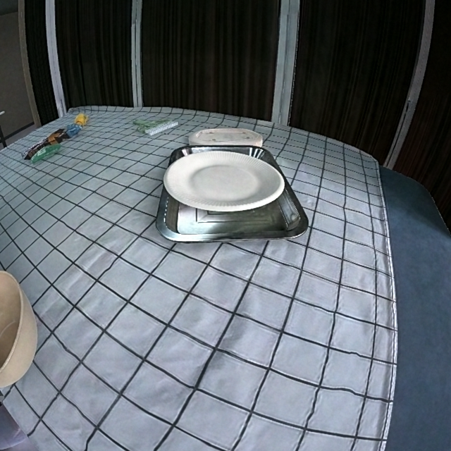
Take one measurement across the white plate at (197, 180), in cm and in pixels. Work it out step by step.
True size ≈ 17.4 cm
Edges: (163, 181), (283, 181)
Size in pixels = 283 - 163 = 120 px
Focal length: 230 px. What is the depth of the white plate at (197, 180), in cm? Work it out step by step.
Depth = focal length * true size / size in pixels = 230 * 17.4 / 120 = 33.3 cm
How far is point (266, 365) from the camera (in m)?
0.159
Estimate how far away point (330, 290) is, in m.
0.214
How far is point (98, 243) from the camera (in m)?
0.247
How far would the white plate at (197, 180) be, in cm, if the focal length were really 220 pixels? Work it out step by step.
Depth = focal length * true size / size in pixels = 220 * 17.4 / 120 = 31.9 cm
